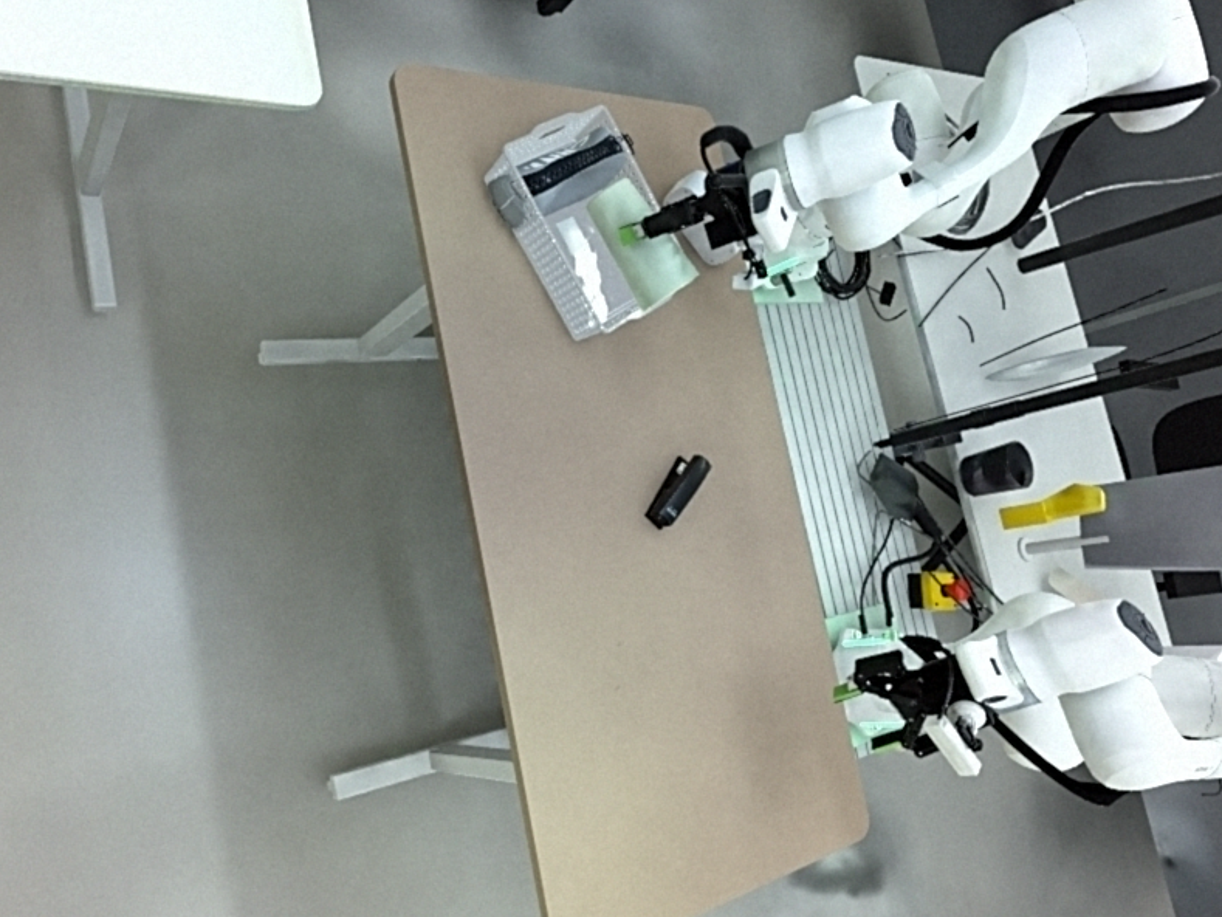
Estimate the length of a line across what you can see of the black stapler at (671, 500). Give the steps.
Real span ≈ 12.2 cm
Endpoints: (656, 526), (699, 453)
Apparent span = √((699 − 656)² + (526 − 453)²) = 85 px
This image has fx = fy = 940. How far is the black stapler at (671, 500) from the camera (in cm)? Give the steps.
Distance from the camera = focal length × real span / apparent span = 940 × 12.2 / 85 = 134.9 cm
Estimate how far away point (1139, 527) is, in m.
1.700
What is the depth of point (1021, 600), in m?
1.394
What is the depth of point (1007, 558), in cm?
185.5
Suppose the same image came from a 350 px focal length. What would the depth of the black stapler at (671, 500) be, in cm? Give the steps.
Distance from the camera = focal length × real span / apparent span = 350 × 12.2 / 85 = 50.2 cm
